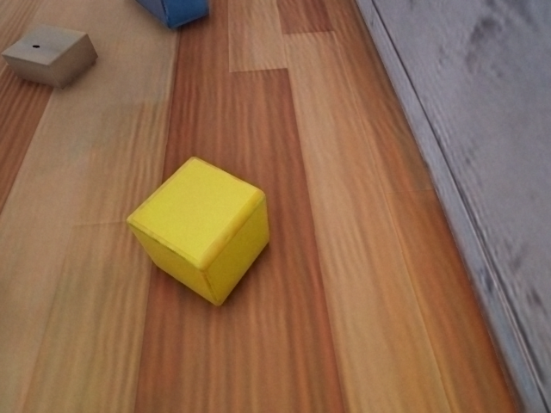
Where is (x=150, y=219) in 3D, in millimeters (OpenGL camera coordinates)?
(-35, -4, -100)

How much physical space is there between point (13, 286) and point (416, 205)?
5.71 inches

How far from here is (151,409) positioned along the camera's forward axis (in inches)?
3.95

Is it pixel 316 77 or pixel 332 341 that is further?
pixel 316 77

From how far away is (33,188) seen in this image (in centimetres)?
14.6

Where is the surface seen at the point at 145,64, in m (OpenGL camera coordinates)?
(-0.069, 0.075, -0.192)

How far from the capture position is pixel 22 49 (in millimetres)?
178

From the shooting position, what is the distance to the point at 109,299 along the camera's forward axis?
0.389ft

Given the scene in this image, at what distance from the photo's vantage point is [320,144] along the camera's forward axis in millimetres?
156

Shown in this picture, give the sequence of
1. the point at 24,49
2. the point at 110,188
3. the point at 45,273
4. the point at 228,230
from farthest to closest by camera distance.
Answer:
the point at 24,49 > the point at 110,188 > the point at 45,273 > the point at 228,230

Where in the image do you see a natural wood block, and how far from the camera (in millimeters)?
(37, 56), 174 millimeters

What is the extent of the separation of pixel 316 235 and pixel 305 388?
50mm

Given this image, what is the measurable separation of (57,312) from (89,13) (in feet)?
0.633

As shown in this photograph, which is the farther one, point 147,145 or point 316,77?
point 316,77

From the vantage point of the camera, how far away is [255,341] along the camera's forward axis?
0.110 meters

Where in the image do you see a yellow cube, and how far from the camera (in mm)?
[225,212], 101 mm

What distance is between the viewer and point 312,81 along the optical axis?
0.181 m

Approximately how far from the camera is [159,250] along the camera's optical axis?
104 mm

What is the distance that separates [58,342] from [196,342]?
0.141ft
